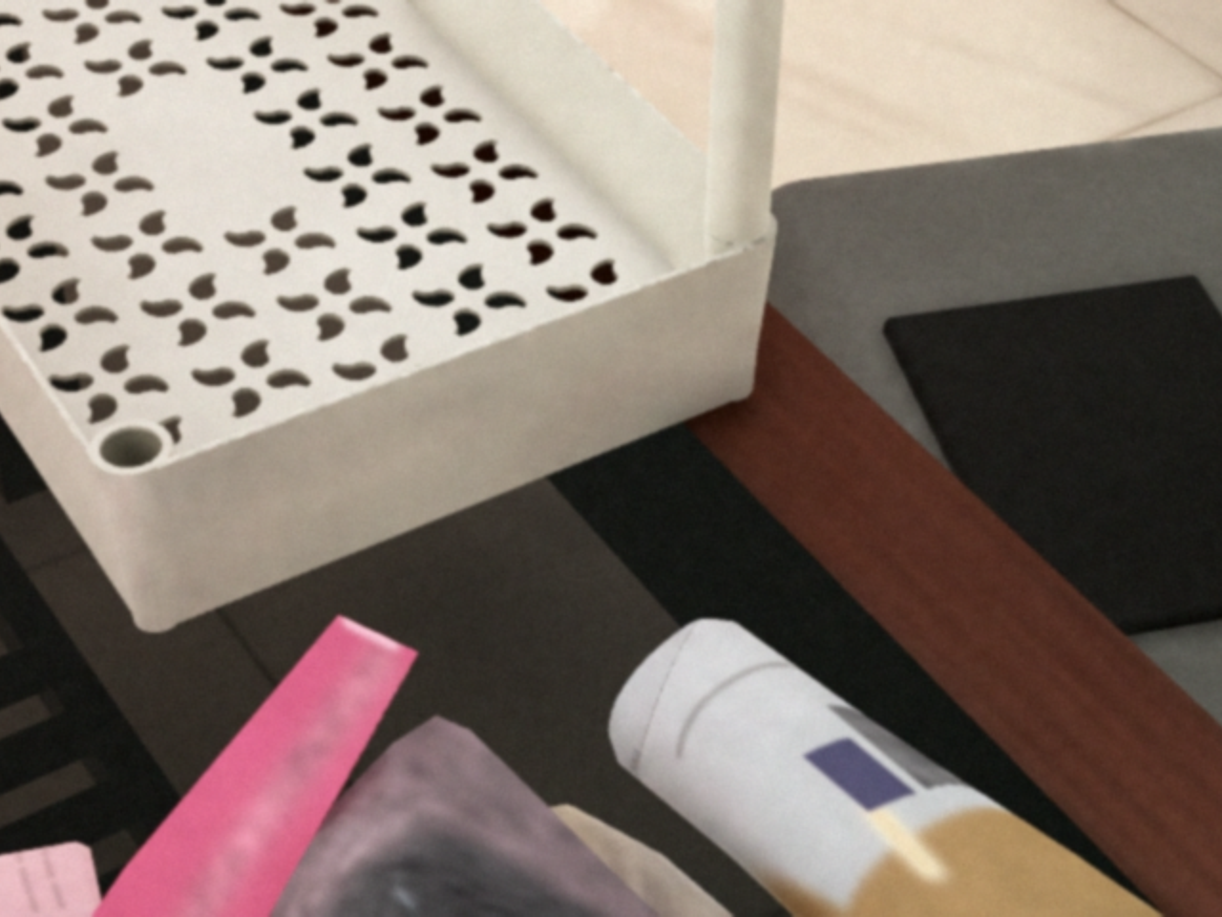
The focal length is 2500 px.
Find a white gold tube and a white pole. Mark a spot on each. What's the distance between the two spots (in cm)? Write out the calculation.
White gold tube: pixel (808, 780), depth ≈ 53.8 cm
White pole: pixel (741, 79), depth ≈ 60.6 cm
Gap in the image plane ≈ 16.2 cm
Depth gap = 60.6 − 53.8 = 6.8 cm
Distance = √(gap in the image plane² + depth gap²) = √(16.2² + 6.8²) = 17.6 cm
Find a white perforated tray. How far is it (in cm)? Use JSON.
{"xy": [426, 428], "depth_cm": 61.4}
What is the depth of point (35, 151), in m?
0.726
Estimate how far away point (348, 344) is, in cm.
66.7
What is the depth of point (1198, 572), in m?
0.979
